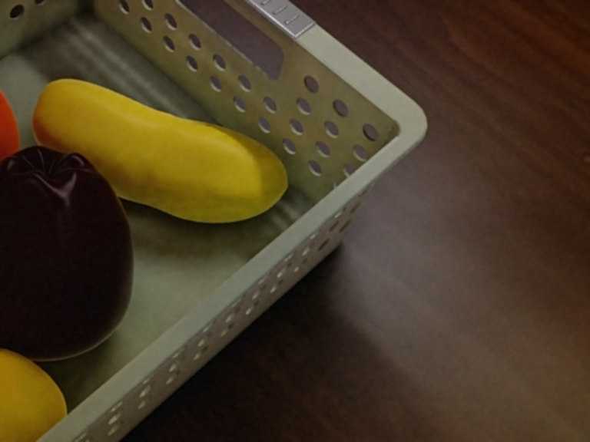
### the depth at the short banana near (240,176), in inches?
16.2

### the depth at the point at (254,121), in inches?
17.5

### the depth at the point at (121,295), in inches?
14.3

### the depth at the point at (551,260), in inches?
18.0

